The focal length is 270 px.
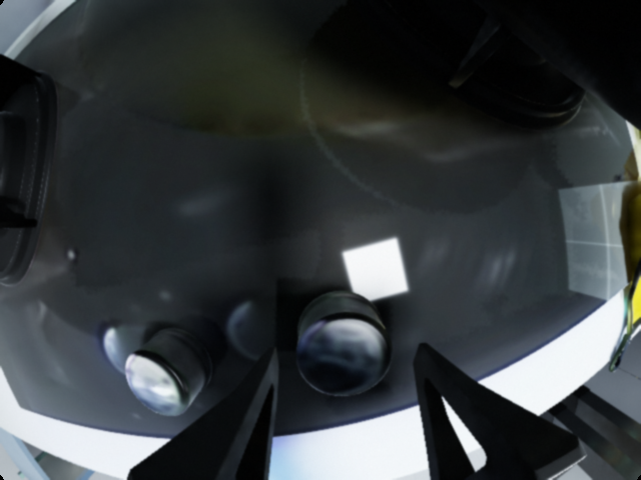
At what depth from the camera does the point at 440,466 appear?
6.9 centimetres

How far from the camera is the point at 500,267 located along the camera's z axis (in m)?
0.139

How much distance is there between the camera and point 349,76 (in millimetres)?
133

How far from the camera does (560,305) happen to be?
0.141 metres

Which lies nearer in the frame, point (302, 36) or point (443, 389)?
point (443, 389)

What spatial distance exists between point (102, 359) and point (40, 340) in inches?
3.80

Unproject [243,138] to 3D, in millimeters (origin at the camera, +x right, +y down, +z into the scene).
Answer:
(-41, -54, 136)

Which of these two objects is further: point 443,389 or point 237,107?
point 237,107

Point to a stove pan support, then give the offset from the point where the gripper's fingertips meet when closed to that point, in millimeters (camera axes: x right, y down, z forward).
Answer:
[471, 62], offset (64, -138, -3)

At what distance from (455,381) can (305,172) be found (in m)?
0.114

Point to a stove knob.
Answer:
(328, 361)

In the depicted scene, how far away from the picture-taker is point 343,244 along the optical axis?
13.9 cm

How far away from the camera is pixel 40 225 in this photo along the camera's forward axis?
0.137 m

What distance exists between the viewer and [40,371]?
146 millimetres

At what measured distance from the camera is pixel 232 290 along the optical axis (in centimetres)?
14.0

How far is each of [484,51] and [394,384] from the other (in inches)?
7.28

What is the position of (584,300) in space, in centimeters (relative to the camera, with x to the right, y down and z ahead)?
(20.8, 4.8, 14.1)

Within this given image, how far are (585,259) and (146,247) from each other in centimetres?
30.4

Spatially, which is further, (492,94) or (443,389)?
(492,94)
